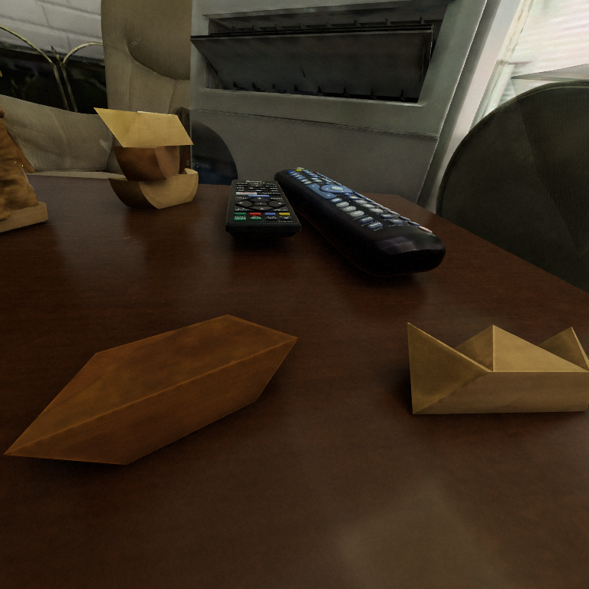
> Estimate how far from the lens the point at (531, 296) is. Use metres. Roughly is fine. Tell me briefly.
I'd say 0.15 meters.
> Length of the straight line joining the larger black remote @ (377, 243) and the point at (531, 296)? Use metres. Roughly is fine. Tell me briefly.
My estimate is 0.10 meters.
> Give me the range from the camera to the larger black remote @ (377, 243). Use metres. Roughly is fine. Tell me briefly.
It's roughly 0.13 meters from the lens.
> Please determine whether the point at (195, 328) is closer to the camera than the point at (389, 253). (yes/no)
yes
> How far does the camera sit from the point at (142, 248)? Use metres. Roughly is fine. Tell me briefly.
It's 0.16 meters away.
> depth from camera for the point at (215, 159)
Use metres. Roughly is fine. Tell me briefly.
I'd estimate 0.49 meters.
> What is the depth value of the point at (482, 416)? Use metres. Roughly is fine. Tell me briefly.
0.08 meters or so.
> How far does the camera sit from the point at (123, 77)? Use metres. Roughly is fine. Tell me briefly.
0.87 meters or so.
